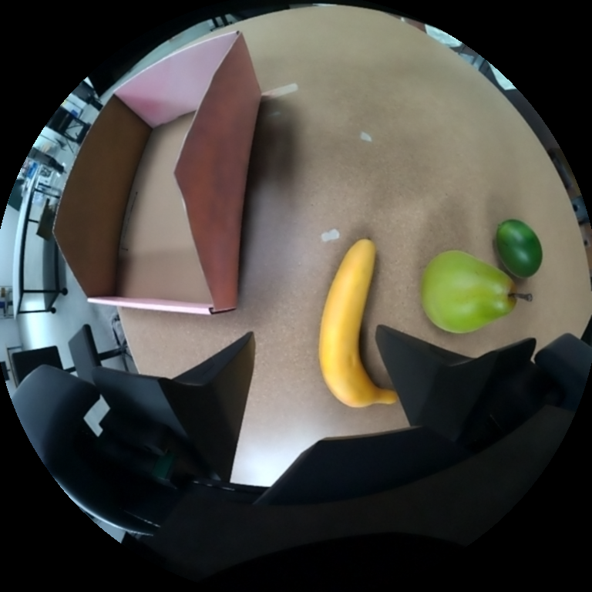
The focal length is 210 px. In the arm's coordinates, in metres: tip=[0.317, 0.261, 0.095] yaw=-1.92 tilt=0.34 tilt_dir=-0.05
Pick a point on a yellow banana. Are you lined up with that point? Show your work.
Yellow banana: pixel (341, 363)
Where the gripper would land: (318, 319)
Offset right in the picture ~ 0.016 m
Offset up in the picture ~ -0.030 m
Picture right, in the arm's axes = (cos(yaw), sin(yaw)) = (cos(-1.92), sin(-1.92)) = (-0.342, -0.940)
Picture up, in the arm's axes = (-sin(yaw), cos(yaw)) = (0.940, -0.342)
Move = offset right * picture right + offset up * picture up = 0.016 * (-0.342, -0.940) + (-0.030) * (0.940, -0.342) = (-0.034, -0.005) m
Target = tip + move = (0.317, 0.261) + (-0.034, -0.005) = (0.283, 0.256) m
Length of the move = sqrt((-0.034)**2 + (-0.005)**2) = 0.034 m
Lined up (within 0.02 m)? 0.034 >= 0.02, so no
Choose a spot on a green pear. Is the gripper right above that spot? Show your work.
Green pear: pixel (450, 291)
Where the gripper would land: (318, 319)
Offset right in the picture ~ 0.102 m
Offset up in the picture ~ 0.020 m
Picture right, in the arm's axes = (cos(yaw), sin(yaw)) = (cos(-1.92), sin(-1.92)) = (-0.342, -0.940)
Picture up, in the arm's axes = (-sin(yaw), cos(yaw)) = (0.940, -0.342)
Move = offset right * picture right + offset up * picture up = 0.102 * (-0.342, -0.940) + 0.020 * (0.940, -0.342) = (-0.016, -0.103) m
Target = tip + move = (0.317, 0.261) + (-0.016, -0.103) = (0.301, 0.158) m
Length of the move = sqrt((-0.016)**2 + (-0.103)**2) = 0.104 m
Lined up (within 0.02 m)? 0.104 >= 0.02, so no
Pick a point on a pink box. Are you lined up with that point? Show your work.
Pink box: pixel (179, 141)
Where the gripper would land: (318, 319)
Offset right in the picture ~ -0.178 m
Offset up in the picture ~ 0.253 m
Picture right, in the arm's axes = (cos(yaw), sin(yaw)) = (cos(-1.92), sin(-1.92)) = (-0.342, -0.940)
Picture up, in the arm's axes = (-sin(yaw), cos(yaw)) = (0.940, -0.342)
Move = offset right * picture right + offset up * picture up = -0.178 * (-0.342, -0.940) + 0.253 * (0.940, -0.342) = (0.299, 0.081) m
Target = tip + move = (0.317, 0.261) + (0.299, 0.081) = (0.616, 0.342) m
Length of the move = sqrt(0.299**2 + 0.081**2) = 0.310 m
Lined up (within 0.02 m)? 0.310 >= 0.02, so no
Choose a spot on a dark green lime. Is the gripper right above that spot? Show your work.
Dark green lime: pixel (517, 240)
Where the gripper would land: (318, 319)
Offset right in the picture ~ 0.216 m
Offset up in the picture ~ 0.069 m
Picture right, in the arm's axes = (cos(yaw), sin(yaw)) = (cos(-1.92), sin(-1.92)) = (-0.342, -0.940)
Picture up, in the arm's axes = (-sin(yaw), cos(yaw)) = (0.940, -0.342)
Move = offset right * picture right + offset up * picture up = 0.216 * (-0.342, -0.940) + 0.069 * (0.940, -0.342) = (-0.009, -0.227) m
Target = tip + move = (0.317, 0.261) + (-0.009, -0.227) = (0.308, 0.034) m
Length of the move = sqrt((-0.009)**2 + (-0.227)**2) = 0.227 m
Lined up (within 0.02 m)? 0.227 >= 0.02, so no
